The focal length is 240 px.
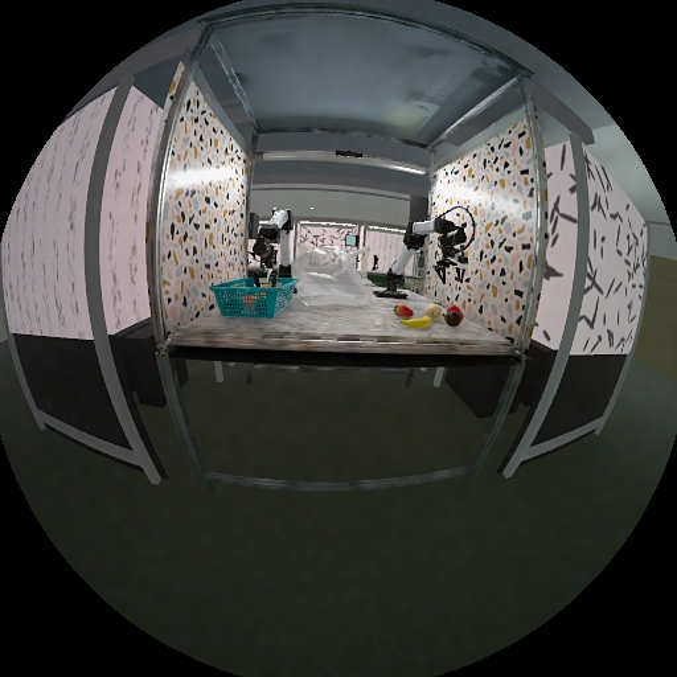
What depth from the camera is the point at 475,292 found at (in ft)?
3.419

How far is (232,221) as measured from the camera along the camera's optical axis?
3.880ft

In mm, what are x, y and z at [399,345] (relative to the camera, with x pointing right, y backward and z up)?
(170, -656, -20)

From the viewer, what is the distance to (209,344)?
612mm

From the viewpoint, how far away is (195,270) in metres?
0.824

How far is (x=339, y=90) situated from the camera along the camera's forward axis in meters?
0.790

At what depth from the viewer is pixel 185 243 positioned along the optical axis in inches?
28.49

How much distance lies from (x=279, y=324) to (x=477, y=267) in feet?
3.146

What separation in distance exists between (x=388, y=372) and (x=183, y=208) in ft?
5.576

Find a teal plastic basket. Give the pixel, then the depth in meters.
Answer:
[274,310], 0.756 meters

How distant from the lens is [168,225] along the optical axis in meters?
0.585

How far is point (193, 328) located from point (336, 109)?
1.438 metres

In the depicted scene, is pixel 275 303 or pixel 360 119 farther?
pixel 360 119

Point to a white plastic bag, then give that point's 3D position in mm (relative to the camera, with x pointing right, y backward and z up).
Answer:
(318,275), at (-87, -1001, 266)

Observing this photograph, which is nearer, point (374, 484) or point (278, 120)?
point (374, 484)

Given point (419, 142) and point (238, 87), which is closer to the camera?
point (238, 87)

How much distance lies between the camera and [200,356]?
0.621 m

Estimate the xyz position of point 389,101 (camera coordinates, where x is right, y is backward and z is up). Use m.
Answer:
(0.278, -0.849, 1.296)

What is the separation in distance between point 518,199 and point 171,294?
4.376 ft
